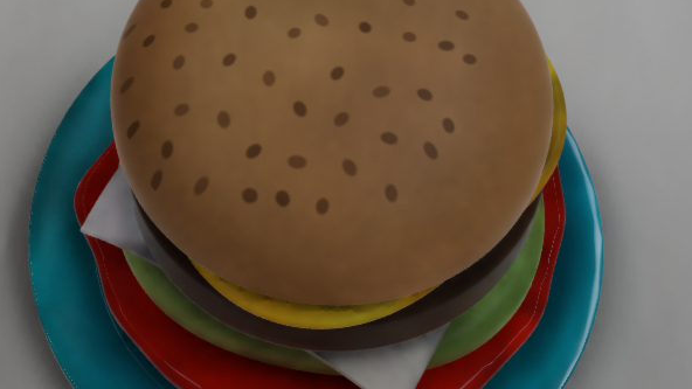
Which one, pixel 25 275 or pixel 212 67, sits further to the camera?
pixel 25 275

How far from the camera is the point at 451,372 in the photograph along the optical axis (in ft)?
0.727

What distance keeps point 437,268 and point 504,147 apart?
0.062 ft

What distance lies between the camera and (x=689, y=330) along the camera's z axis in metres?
0.253

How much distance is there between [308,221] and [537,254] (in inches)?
2.06

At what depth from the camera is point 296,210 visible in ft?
0.613

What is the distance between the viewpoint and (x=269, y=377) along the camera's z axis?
0.220 m

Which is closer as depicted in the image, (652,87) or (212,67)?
(212,67)

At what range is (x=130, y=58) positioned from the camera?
0.201 meters

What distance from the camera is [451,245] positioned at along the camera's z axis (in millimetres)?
192

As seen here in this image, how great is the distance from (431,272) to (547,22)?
104 millimetres

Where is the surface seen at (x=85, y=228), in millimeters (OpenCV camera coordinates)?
(-41, 5, 224)

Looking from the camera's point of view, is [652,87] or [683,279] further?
[652,87]

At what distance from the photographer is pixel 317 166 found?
0.187 meters

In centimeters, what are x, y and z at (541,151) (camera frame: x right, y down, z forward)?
(2.8, -0.6, 20.1)

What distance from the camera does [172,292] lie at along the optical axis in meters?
0.218

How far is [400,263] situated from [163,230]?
1.35 inches
